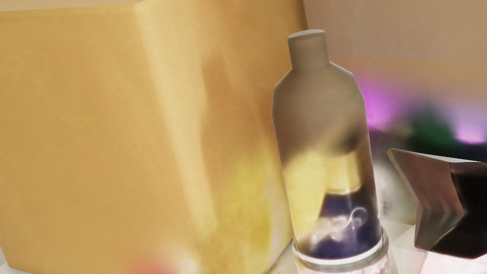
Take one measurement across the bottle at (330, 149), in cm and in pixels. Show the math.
Real size: about 7.5 cm
Opposite edges: (279, 156), (370, 144)
Size in pixels = sqrt((370 - 279)^2 + (156 - 144)^2) = 92 px
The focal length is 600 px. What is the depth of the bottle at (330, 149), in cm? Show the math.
Distance from the camera = focal length * real size / size in pixels = 600 * 7.5 / 92 = 48.9 cm
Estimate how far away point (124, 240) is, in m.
0.600
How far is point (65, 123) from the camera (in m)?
0.558
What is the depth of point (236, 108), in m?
0.577
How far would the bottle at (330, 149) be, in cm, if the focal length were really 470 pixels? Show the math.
Distance from the camera = focal length * real size / size in pixels = 470 * 7.5 / 92 = 38.3 cm
